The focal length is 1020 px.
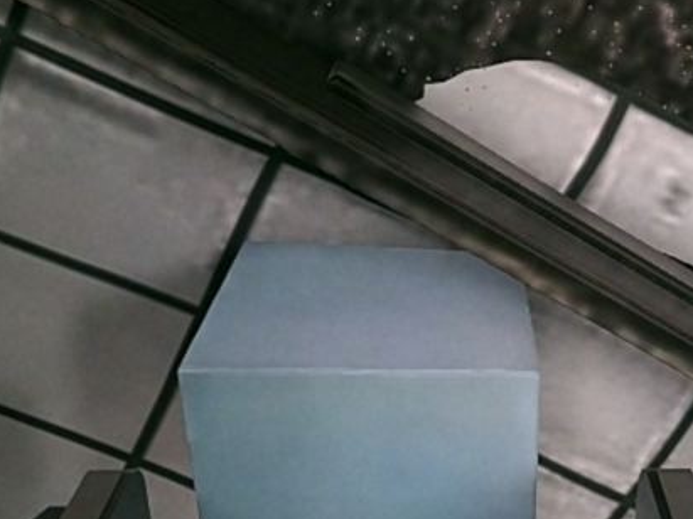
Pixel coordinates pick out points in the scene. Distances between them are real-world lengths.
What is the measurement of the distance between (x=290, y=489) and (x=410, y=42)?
7.4 centimetres

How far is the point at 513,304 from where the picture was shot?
0.163 metres

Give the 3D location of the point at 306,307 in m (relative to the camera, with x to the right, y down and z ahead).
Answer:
(-0.006, 0.008, 0.162)

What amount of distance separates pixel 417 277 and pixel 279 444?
0.136 feet

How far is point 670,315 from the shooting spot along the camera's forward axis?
0.154m

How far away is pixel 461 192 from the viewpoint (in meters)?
0.150

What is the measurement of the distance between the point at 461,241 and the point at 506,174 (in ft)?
0.068

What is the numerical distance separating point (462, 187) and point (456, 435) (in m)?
0.037

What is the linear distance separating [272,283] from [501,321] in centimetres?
3.9

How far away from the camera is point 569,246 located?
15.7cm

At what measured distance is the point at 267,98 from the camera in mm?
142

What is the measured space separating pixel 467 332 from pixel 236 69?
0.051 meters

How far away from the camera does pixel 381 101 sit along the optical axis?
15.8cm

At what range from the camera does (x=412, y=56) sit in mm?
169

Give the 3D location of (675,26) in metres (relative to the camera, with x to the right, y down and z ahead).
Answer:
(0.054, -0.039, 0.164)

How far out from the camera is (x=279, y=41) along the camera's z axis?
16.6 cm

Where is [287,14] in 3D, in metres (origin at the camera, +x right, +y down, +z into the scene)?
(-0.009, -0.040, 0.168)

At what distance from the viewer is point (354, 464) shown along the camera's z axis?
149 millimetres
